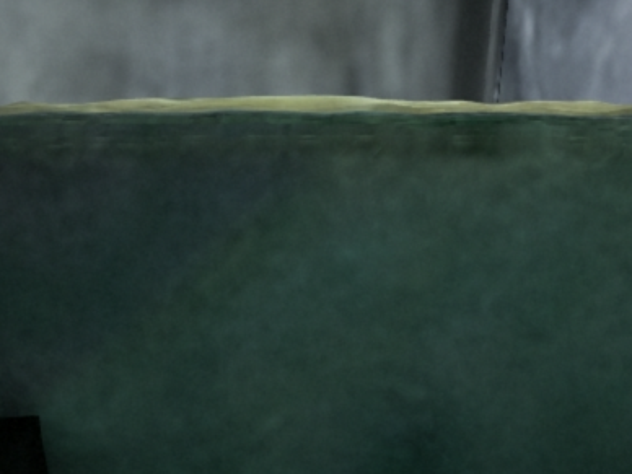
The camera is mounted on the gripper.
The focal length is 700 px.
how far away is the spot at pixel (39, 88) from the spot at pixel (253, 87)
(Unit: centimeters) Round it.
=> Roughly 8 cm.
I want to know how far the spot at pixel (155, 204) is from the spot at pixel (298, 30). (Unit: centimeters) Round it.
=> Roughly 22 cm.
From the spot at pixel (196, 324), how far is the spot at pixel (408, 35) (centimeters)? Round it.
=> Roughly 22 cm.
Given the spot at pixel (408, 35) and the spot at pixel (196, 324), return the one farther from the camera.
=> The spot at pixel (408, 35).
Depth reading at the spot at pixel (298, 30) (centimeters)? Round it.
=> Roughly 26 cm.
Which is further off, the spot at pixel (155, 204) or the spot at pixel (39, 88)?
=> The spot at pixel (39, 88).
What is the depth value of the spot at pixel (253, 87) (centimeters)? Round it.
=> Roughly 27 cm.
